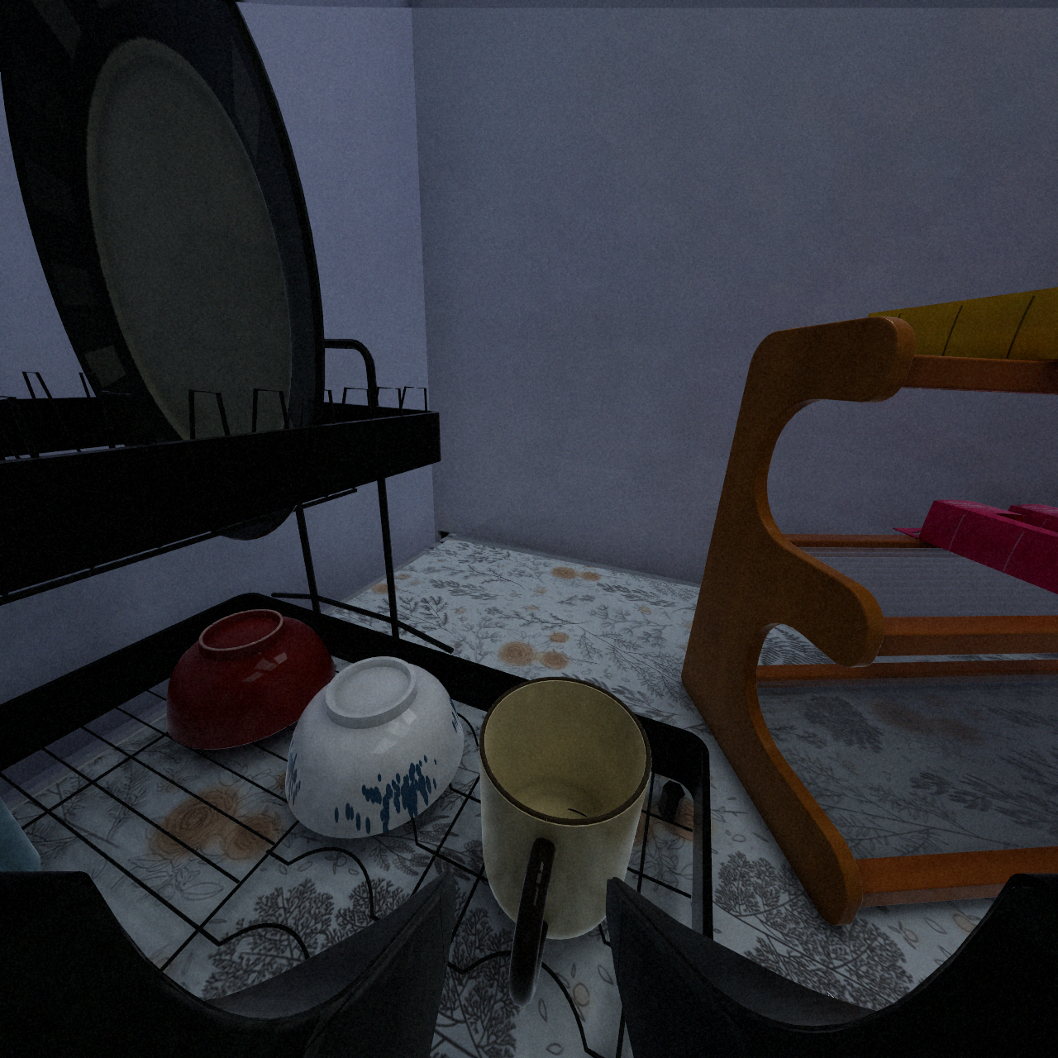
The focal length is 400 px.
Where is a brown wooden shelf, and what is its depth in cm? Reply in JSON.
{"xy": [952, 772], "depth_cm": 29.3}
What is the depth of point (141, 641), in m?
0.322
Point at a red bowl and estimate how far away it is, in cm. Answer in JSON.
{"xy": [261, 651], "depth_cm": 30.0}
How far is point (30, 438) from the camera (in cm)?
9.7
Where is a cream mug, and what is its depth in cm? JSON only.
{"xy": [536, 745], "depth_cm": 24.6}
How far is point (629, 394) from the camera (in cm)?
56.7
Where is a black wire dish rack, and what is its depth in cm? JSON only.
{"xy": [88, 499], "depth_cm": 10.7}
